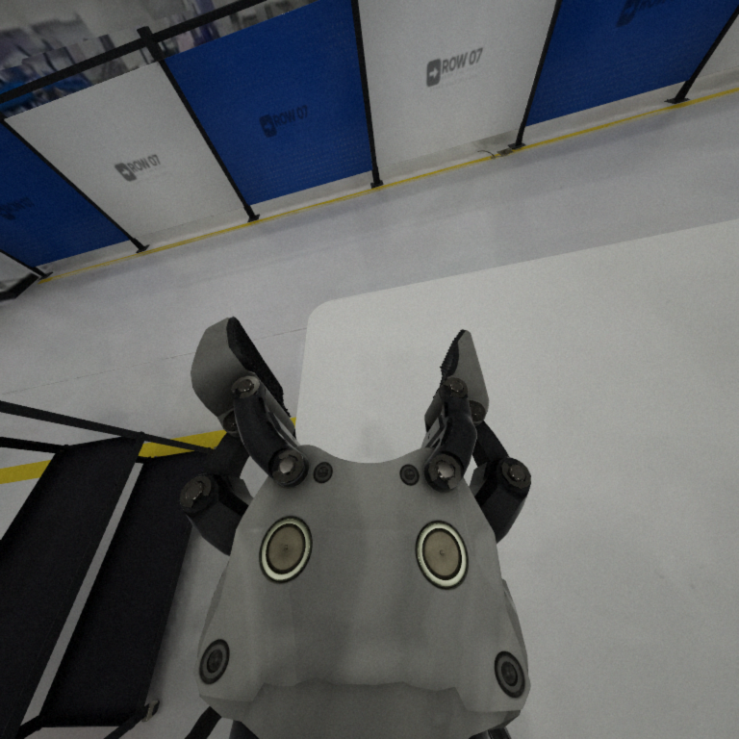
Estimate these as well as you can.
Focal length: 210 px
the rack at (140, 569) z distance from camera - 0.86 meters.
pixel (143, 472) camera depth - 1.06 meters.
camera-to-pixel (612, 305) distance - 0.33 meters.
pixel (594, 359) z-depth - 0.29 meters.
